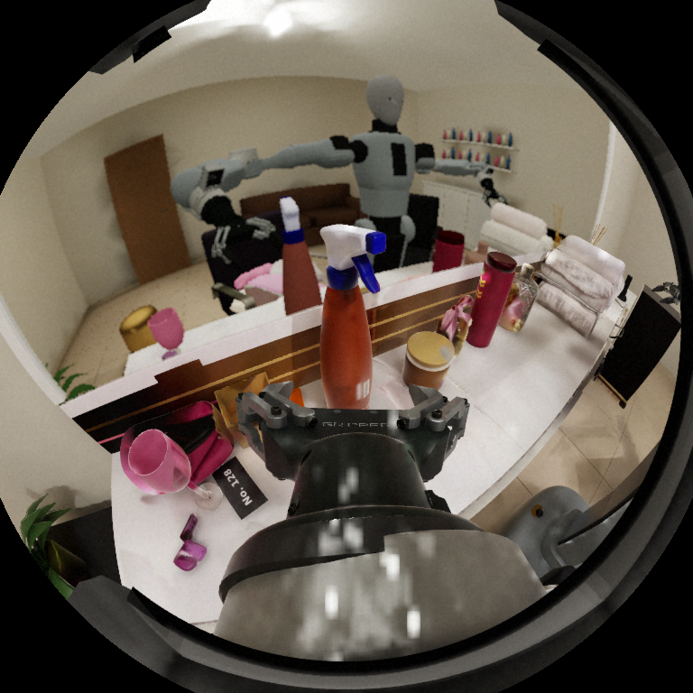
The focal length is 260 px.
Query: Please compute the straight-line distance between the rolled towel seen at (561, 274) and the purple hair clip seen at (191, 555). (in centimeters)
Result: 98.6 cm
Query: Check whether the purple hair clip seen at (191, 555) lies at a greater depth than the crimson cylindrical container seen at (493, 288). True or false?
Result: false
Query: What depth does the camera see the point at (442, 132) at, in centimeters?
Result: 26.0 cm
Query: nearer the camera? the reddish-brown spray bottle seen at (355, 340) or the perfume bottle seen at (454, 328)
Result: the reddish-brown spray bottle
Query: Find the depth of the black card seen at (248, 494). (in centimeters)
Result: 28.9 cm
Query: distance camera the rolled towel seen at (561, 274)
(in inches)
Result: 21.4 in
